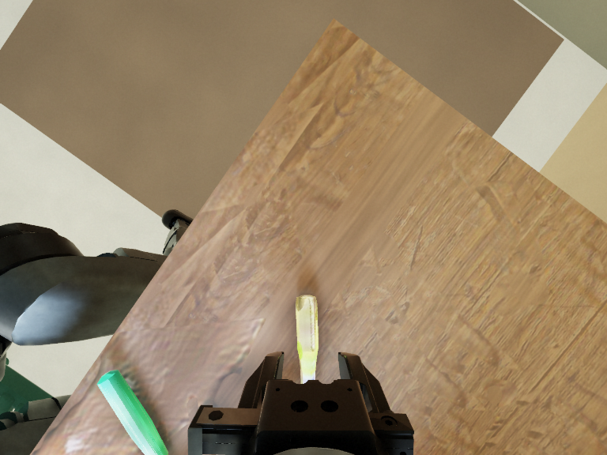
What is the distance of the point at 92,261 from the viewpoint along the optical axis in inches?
12.52

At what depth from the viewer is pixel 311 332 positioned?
0.662 feet

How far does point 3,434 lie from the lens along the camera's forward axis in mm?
346

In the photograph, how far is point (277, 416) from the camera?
0.311 feet

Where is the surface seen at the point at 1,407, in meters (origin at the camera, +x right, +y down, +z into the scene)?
(-0.531, 0.318, 0.526)

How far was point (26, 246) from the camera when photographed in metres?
0.287

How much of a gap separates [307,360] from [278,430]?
115 mm

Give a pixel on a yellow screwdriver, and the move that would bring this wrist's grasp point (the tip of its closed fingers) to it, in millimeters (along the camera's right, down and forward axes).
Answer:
[307,336], offset (-1, -9, 8)

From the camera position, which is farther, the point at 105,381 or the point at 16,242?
the point at 16,242

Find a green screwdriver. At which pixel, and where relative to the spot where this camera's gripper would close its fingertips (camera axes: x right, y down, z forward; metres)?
[120,390], offset (-0.131, 0.032, 0.014)

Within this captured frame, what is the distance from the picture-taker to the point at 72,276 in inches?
11.31

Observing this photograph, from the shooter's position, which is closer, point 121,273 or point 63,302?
point 63,302

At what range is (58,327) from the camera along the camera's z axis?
0.962ft

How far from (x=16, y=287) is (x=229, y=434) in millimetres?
279

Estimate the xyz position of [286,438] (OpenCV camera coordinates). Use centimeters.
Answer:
(-0.5, 6.3, 8.9)

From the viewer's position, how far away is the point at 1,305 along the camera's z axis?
0.260 meters

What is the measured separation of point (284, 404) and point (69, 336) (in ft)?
1.053

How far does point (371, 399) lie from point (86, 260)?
0.319 meters

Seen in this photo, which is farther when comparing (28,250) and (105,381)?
(28,250)
